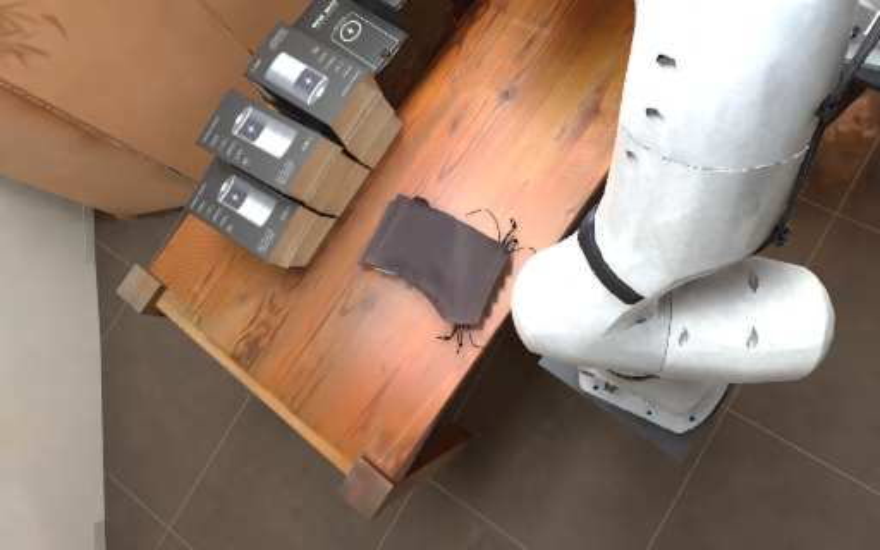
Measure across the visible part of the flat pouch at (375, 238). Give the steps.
True size ≈ 12.0 cm
Edge pixels: (361, 264), (396, 201)
Size in the image = √((396 − 361)² + (264 − 201)²) = 72 px
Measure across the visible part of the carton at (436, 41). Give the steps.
True size ≈ 9.7 cm
Edge pixels: (420, 61), (455, 19)
Size in the image = √((455 − 420)² + (61 − 19)²) = 55 px
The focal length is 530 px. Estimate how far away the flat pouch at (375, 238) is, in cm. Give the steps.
Depth = focal length × true size / size in the image = 530 × 12.0 / 72 = 88.3 cm
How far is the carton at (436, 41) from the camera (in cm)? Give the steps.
Depth = focal length × true size / size in the image = 530 × 9.7 / 55 = 93.5 cm
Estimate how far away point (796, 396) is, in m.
1.355
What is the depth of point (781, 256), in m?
1.423
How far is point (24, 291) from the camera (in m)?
1.634
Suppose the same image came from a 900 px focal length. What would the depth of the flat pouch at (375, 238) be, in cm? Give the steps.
Depth = focal length × true size / size in the image = 900 × 12.0 / 72 = 150.0 cm
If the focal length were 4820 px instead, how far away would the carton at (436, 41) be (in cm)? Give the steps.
Depth = focal length × true size / size in the image = 4820 × 9.7 / 55 = 850.1 cm
